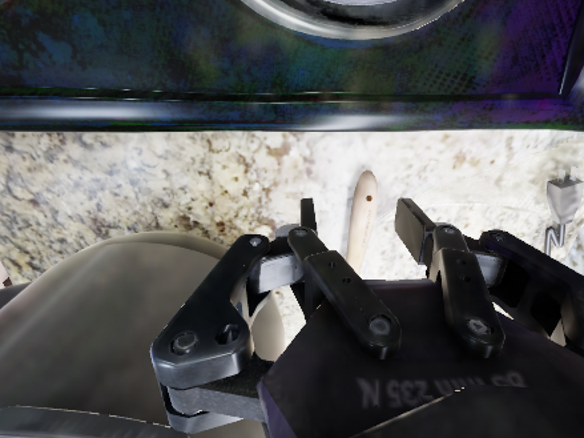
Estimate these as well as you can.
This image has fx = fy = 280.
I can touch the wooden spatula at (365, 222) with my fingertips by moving 1.1 in to the right, 2.0 in down and 3.0 in forward.
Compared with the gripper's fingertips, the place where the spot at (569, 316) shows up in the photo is lower.
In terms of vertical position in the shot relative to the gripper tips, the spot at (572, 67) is further up.
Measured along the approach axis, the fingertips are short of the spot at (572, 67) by 1.5 in.
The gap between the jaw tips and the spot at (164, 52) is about 5.7 in.
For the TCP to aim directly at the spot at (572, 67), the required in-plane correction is 5.7 in to the right and 3.1 in up.
